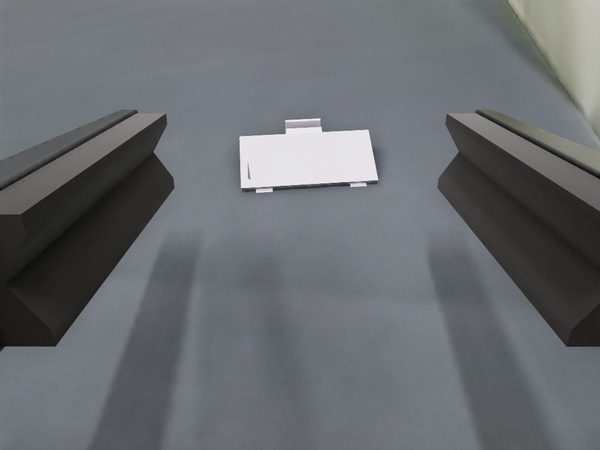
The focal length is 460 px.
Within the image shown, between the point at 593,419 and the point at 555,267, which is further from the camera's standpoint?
the point at 593,419

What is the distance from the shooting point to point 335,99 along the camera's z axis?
20.9cm

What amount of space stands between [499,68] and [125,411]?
0.219 m

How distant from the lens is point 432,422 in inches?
4.32

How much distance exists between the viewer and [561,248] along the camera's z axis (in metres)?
0.073

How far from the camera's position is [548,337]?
0.411 ft

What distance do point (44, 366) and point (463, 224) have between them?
0.131 metres

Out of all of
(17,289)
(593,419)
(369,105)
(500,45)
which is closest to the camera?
(17,289)

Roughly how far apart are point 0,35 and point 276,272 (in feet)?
0.749

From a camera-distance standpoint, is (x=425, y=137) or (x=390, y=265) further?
(x=425, y=137)

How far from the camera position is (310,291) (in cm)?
13.6

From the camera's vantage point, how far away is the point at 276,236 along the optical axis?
5.95 inches

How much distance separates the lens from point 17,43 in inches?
9.77

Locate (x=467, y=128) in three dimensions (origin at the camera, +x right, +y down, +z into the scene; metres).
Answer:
(0.037, -0.021, 0.103)

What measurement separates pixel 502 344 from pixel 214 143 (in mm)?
126

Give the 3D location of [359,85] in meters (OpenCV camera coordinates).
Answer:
(0.028, -0.066, 0.217)

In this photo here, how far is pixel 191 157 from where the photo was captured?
0.589 feet
